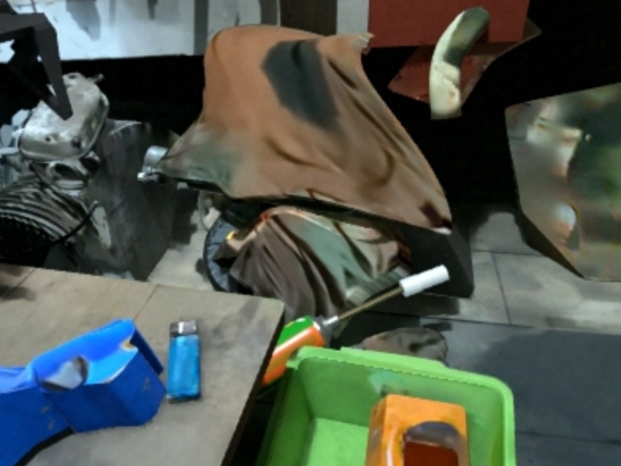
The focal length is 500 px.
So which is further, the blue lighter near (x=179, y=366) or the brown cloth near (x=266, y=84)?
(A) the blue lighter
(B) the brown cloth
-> B
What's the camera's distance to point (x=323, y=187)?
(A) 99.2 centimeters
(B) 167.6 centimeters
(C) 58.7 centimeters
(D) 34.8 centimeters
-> C
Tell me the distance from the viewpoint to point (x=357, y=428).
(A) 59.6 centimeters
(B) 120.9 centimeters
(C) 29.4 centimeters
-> A
